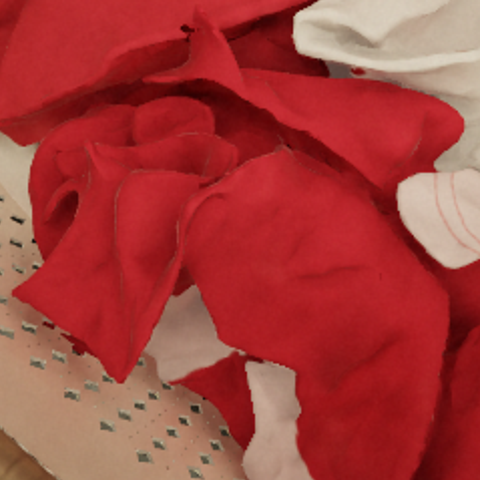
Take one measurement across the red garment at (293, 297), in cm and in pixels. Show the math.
Real size ≈ 12.1 cm
Edges: (212, 403), (443, 102)
Size in the image = √((443 - 212)² + (403 - 102)²) = 379 px
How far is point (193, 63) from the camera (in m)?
0.25
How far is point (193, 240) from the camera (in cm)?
21.4
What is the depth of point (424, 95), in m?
0.23
